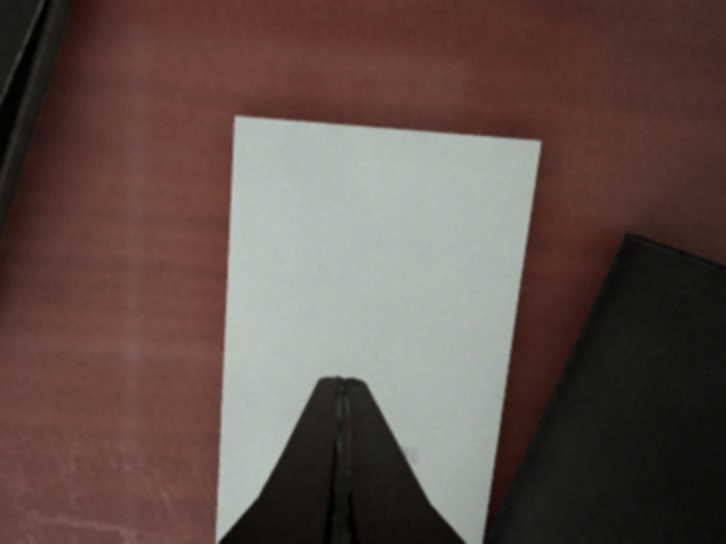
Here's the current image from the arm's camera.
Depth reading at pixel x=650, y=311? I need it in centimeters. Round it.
14 cm
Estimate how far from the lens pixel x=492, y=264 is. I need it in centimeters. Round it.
16 cm
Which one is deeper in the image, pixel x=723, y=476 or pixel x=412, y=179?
pixel x=412, y=179
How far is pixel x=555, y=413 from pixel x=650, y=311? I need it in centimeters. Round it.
4 cm
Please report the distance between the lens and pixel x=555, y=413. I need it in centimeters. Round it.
16 cm
